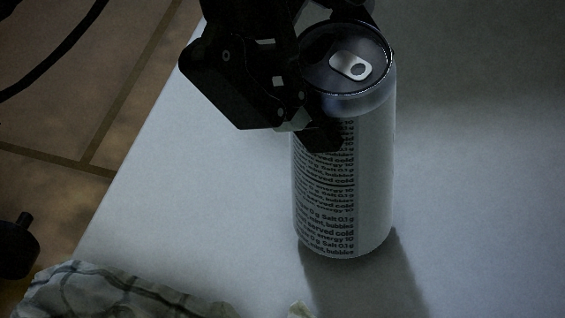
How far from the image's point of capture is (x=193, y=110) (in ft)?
4.403

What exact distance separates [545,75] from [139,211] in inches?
10.28

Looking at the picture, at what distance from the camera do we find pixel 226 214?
1295 millimetres

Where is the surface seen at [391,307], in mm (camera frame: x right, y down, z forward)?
(62, 84, 1252)

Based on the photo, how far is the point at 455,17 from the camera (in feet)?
4.517

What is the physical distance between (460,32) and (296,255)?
193 mm

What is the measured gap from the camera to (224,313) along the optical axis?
1.245m

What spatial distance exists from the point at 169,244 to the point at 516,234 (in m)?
0.201

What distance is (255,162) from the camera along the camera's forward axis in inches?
51.84

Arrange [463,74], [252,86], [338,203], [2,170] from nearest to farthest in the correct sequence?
[252,86] → [338,203] → [463,74] → [2,170]

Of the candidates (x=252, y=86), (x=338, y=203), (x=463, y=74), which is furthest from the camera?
(x=463, y=74)

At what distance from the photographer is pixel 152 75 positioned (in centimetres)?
232.5

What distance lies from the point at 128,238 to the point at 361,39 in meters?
0.208

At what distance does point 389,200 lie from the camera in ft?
4.077

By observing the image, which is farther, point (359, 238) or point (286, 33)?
point (359, 238)

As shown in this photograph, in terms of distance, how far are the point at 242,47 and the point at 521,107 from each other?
28.4 centimetres

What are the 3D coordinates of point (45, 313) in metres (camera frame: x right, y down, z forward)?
(-0.135, 0.087, 1.257)

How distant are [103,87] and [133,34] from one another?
0.248 feet

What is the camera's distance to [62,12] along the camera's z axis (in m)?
2.383

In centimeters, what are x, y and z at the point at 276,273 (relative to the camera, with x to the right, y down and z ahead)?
(-0.3, 6.6, 126.9)

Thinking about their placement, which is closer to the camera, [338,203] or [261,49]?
[261,49]

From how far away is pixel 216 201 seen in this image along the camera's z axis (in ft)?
4.268

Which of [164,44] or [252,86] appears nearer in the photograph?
[252,86]
